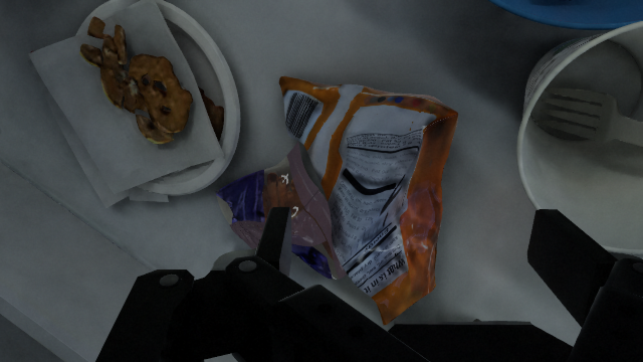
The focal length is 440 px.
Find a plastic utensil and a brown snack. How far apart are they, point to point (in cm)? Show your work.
Plastic utensil: pixel (628, 130), depth ~ 20.1 cm
Brown snack: pixel (154, 107), depth ~ 33.4 cm
Offset in the image plane ~ 26.8 cm
Depth offset = 33.4 - 20.1 = 13.3 cm
Straight-line distance = sqrt(offset in the image plane**2 + depth offset**2) = sqrt(26.8**2 + 13.3**2) = 29.9 cm
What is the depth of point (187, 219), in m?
0.39
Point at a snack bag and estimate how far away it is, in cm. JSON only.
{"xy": [375, 201], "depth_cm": 25.3}
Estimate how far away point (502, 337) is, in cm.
9.3
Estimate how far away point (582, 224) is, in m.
0.19
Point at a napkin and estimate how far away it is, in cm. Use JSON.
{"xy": [120, 153], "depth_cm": 35.0}
